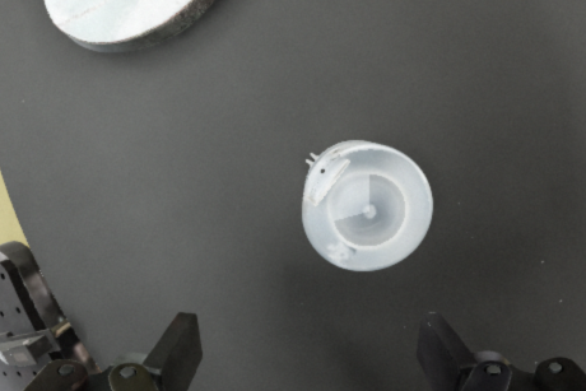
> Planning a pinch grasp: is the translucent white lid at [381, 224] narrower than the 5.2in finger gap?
yes
